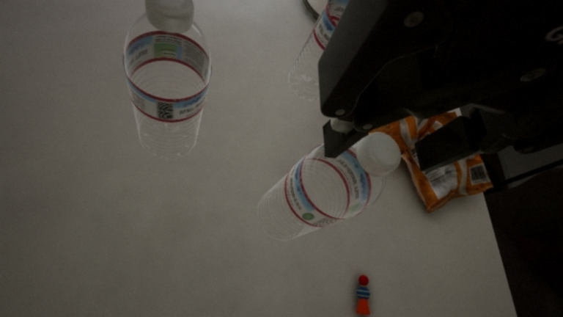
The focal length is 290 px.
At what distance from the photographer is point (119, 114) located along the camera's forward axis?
335 mm

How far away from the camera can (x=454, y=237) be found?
433 millimetres

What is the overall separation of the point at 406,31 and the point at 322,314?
0.32 m

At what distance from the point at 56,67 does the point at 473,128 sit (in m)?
0.41

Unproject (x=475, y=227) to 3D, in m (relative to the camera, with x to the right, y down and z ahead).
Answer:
(0.305, 0.108, 0.456)

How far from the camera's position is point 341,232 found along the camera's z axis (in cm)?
37.3

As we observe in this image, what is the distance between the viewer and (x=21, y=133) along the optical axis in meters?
0.29

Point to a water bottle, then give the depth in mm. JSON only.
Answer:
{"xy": [290, 214], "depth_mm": 260}

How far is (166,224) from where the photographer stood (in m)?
0.31

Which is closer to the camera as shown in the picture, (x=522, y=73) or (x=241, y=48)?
(x=522, y=73)

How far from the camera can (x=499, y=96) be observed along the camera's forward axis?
11.5 cm

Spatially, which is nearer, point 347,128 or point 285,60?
point 347,128

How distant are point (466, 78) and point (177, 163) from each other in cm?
30.1

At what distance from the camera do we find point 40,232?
269 millimetres

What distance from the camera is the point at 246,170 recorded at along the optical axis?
36.1 centimetres

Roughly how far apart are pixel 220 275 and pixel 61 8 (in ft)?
1.24

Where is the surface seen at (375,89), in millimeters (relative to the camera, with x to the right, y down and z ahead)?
(42, -31, 130)

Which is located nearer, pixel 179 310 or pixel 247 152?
pixel 179 310
